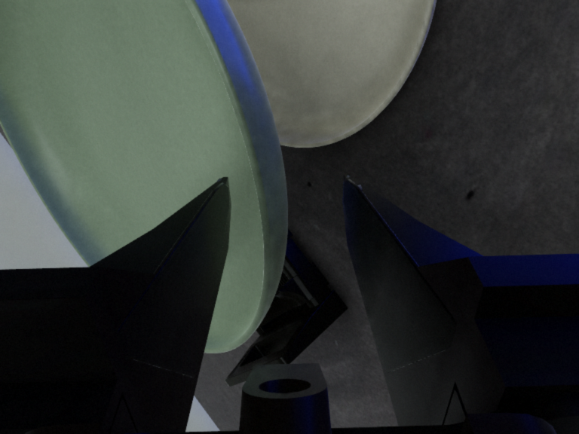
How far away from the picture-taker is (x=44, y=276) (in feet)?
0.203

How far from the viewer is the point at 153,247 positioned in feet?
0.309

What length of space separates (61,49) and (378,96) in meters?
0.162

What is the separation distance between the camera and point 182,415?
0.330 feet

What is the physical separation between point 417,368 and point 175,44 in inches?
4.94

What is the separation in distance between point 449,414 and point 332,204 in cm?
26.4

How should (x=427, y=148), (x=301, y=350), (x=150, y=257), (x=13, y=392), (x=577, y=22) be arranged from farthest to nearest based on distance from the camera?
(x=301, y=350)
(x=427, y=148)
(x=577, y=22)
(x=150, y=257)
(x=13, y=392)

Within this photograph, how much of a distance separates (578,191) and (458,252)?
0.171 metres

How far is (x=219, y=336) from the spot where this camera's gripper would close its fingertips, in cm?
8.2

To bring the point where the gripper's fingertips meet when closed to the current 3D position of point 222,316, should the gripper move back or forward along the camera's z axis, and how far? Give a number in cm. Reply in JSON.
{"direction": "forward", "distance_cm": 5.9}

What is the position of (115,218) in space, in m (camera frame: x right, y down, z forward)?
(-0.098, 0.001, 0.252)

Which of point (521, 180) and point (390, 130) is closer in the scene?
point (521, 180)

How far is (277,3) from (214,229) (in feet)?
0.705

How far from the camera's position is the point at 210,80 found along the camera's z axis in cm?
14.7

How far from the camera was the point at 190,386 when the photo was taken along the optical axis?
105 mm

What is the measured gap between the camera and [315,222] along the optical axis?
35.4 centimetres

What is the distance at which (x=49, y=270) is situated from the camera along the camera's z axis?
6.3cm

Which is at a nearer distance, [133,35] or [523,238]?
[133,35]

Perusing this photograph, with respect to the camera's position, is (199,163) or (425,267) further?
(199,163)

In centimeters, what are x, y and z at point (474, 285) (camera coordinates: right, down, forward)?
(2.5, 0.9, 6.1)

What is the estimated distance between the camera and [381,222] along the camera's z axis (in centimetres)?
9.8

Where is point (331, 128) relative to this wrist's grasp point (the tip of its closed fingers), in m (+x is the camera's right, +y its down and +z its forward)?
(0.027, -0.048, 0.141)

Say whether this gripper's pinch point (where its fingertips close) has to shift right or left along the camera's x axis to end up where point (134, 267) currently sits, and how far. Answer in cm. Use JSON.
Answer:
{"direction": "left", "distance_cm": 2.9}

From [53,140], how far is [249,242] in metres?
0.146

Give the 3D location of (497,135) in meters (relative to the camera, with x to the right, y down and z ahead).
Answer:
(0.108, -0.043, 0.234)

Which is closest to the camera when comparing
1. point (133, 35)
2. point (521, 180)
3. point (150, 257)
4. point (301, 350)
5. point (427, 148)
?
point (150, 257)

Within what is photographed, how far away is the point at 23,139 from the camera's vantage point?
0.246 metres
